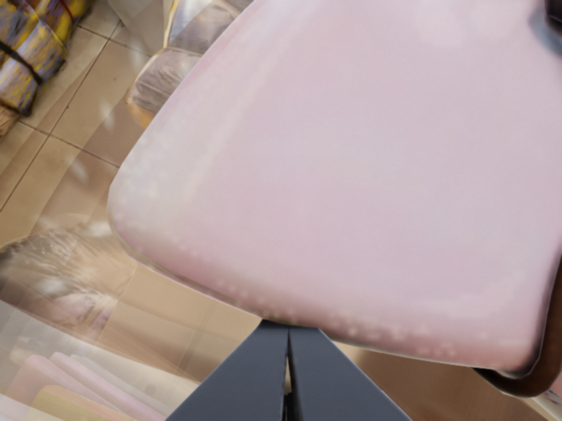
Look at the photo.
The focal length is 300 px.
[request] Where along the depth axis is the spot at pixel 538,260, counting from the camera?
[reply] 3.4 inches.
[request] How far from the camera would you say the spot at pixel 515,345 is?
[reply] 3.2 inches.
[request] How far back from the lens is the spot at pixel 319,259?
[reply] 3.0 inches.
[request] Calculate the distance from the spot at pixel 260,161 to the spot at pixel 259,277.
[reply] 1.2 inches.
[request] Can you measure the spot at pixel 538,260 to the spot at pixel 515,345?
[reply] 1.0 inches.
